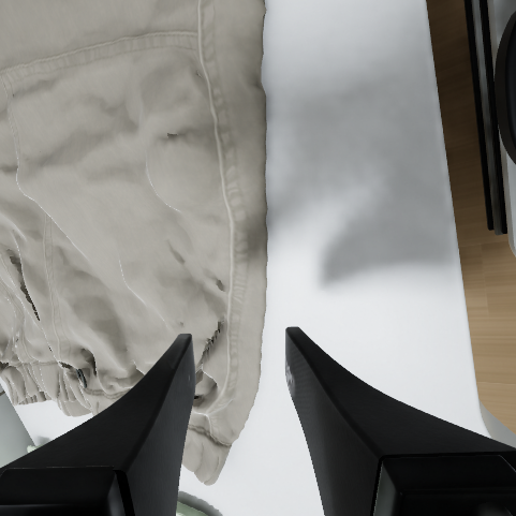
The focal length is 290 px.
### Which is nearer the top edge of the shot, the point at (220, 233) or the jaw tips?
the point at (220, 233)

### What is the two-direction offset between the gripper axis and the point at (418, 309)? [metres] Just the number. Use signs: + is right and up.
(0.077, 0.012)

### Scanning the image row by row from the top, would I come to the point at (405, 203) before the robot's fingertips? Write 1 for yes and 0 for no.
1

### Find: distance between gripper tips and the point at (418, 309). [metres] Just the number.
0.078

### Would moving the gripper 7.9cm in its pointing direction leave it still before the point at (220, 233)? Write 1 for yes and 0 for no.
0

